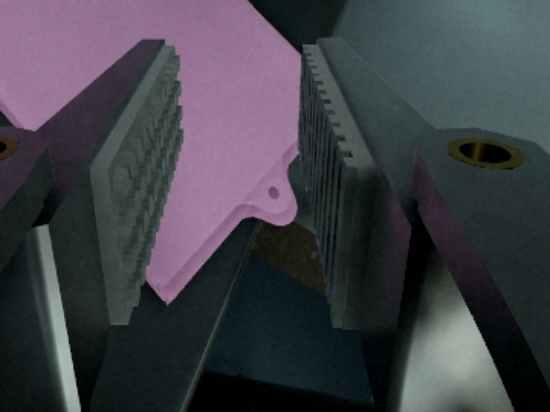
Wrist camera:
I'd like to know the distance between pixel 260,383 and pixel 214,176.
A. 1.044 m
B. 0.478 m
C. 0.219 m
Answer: B
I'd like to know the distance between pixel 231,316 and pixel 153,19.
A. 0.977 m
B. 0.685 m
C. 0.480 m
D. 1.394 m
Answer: B
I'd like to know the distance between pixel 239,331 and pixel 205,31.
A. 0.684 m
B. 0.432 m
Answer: A
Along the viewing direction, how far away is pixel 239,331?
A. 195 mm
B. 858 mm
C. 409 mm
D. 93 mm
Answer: B
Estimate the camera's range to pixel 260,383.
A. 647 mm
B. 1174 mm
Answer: A
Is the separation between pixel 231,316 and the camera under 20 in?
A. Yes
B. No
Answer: B
